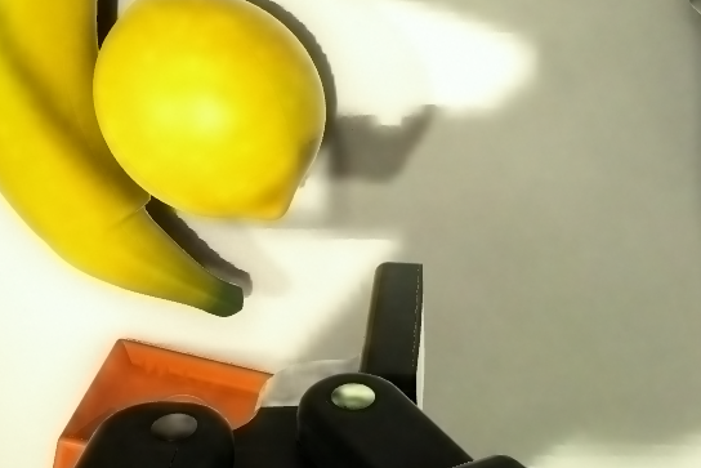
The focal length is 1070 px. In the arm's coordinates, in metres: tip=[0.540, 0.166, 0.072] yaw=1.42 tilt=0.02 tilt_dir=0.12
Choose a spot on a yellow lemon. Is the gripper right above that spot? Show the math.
Yellow lemon: pixel (219, 147)
Spot straight below the gripper: (558, 75)
Offset right in the image ≈ -0.085 m
Offset up in the image ≈ -0.006 m
Image right, in the arm's axes = (cos(yaw), sin(yaw)) = (cos(1.42), sin(1.42)) = (0.150, 0.989)
Image up, in the arm's axes = (-sin(yaw), cos(yaw)) = (-0.989, 0.150)
Move = offset right · image right + offset up · image up = -0.085 · (0.150, 0.989) + (-0.006) · (-0.989, 0.150) = (-0.007, -0.085) m
Goal = tip + move = (0.540, 0.166) + (-0.007, -0.085) = (0.533, 0.081) m
Distance to move = √((-0.007)² + (-0.085)²) = 0.085 m
Lined up (within 0.02 m)? 0.085 ≥ 0.02, so no
